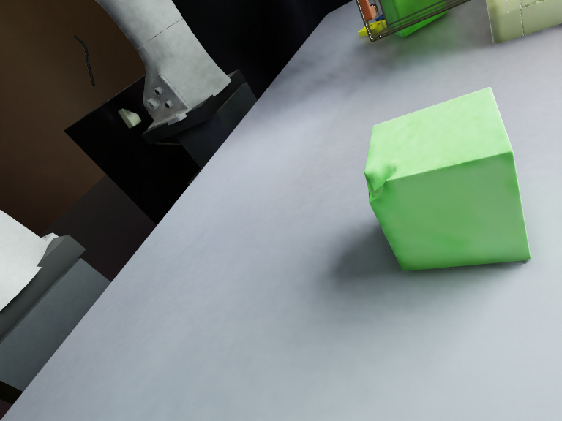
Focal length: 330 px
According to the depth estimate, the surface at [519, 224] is 0.120 meters from the camera.
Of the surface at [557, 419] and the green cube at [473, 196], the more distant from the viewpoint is the green cube at [473, 196].
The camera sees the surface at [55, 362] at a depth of 0.255 meters.
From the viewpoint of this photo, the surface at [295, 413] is 0.133 meters away.
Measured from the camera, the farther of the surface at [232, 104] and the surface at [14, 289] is the surface at [232, 104].
